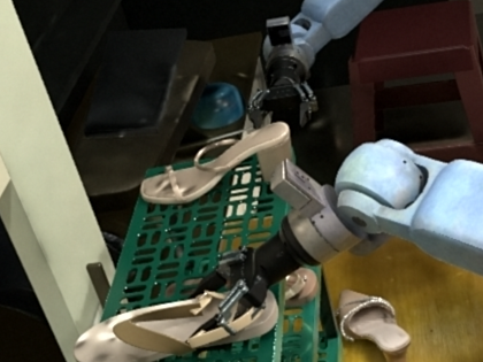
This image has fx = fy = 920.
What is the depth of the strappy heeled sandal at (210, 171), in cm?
145.9
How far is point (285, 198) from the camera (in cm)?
100.8
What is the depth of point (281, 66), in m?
1.59
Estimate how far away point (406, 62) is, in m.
2.54
